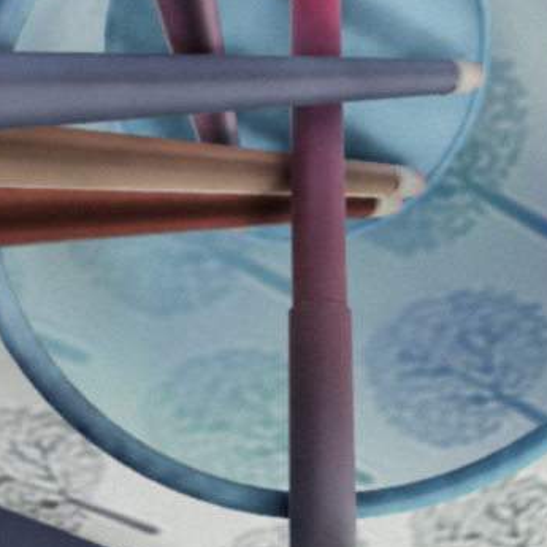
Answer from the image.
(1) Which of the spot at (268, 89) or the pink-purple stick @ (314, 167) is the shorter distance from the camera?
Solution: spot at (268, 89)
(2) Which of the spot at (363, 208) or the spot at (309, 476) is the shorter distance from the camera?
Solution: spot at (309, 476)
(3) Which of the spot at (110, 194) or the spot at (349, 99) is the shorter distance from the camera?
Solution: spot at (110, 194)
